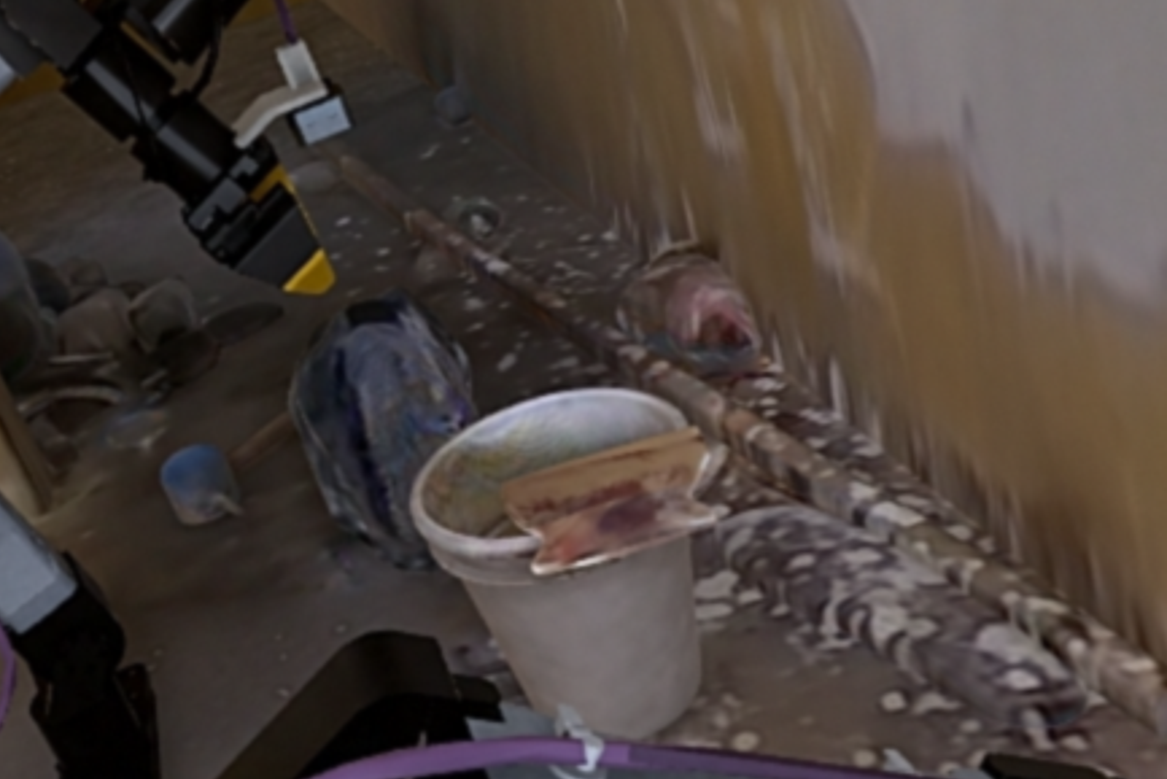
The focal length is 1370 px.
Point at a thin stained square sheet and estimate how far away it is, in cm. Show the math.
Location: (632, 486)
Edges: (523, 528), (700, 478)
Apparent size = sqrt((700 - 523)**2 + (528 - 478)**2) = 184 px
Physical size ~ 10.7 cm
Distance = focal length * physical size / apparent size = 1370 * 10.7 / 184 = 79.7 cm
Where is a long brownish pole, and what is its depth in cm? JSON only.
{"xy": [826, 489], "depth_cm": 104.6}
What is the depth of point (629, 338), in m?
1.36
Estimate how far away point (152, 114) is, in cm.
87.3
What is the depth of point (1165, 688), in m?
0.78
